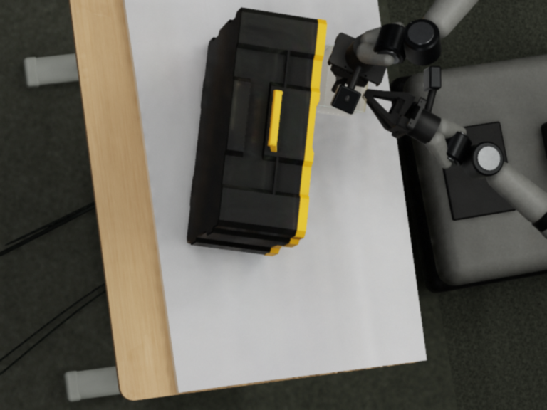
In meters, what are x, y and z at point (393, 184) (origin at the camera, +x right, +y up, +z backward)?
(0.231, 0.039, -3.837)

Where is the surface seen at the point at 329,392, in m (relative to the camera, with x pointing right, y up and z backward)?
(0.124, -0.418, -4.432)

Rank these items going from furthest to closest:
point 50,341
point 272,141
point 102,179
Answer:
1. point 50,341
2. point 102,179
3. point 272,141

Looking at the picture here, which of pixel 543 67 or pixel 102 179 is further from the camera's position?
pixel 543 67

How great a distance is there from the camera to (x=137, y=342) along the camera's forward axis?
3.71 m

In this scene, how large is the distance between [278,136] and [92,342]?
1031 mm

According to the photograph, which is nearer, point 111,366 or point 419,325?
point 419,325

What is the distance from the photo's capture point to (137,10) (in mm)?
3766

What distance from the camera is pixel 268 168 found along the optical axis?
3471 mm

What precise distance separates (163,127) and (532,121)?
1012 millimetres

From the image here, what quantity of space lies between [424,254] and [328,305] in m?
0.68

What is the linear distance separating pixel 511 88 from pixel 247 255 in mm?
928

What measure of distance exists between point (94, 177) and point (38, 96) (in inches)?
26.87

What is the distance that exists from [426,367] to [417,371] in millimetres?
23

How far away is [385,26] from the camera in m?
3.47

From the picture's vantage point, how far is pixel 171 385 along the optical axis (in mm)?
3713

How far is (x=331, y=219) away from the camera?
3.80 meters

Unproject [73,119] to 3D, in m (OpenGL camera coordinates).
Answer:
(-0.439, 0.187, -4.373)

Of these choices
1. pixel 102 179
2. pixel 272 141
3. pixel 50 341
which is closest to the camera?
pixel 272 141

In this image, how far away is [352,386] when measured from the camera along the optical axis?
4.45m

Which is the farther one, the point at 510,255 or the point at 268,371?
the point at 510,255

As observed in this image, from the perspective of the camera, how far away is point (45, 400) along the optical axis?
14.073 feet

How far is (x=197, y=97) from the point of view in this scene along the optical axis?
3772 millimetres
